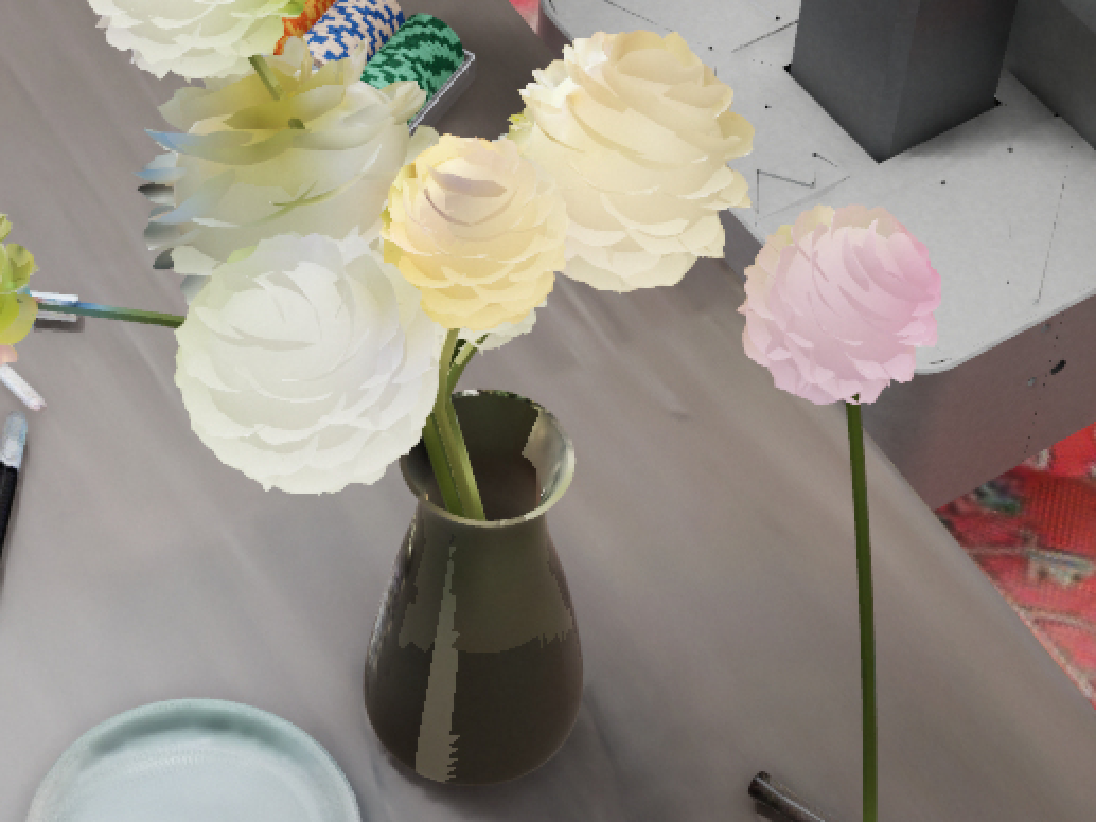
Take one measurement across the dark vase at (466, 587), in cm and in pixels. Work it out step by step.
Real size ≈ 8.5 cm
Endpoints: (383, 587), (568, 587)
Size in the image = 568 - 383 = 185 px
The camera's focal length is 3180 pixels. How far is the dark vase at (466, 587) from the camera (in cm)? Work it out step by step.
Distance = focal length · real size / size in the image = 3180 · 8.5 / 185 = 146.1 cm
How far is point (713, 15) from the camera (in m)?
2.520
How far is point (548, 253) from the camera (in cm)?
128.8
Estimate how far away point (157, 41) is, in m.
1.307
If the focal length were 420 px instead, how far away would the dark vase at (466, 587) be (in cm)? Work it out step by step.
Distance = focal length · real size / size in the image = 420 · 8.5 / 185 = 19.3 cm
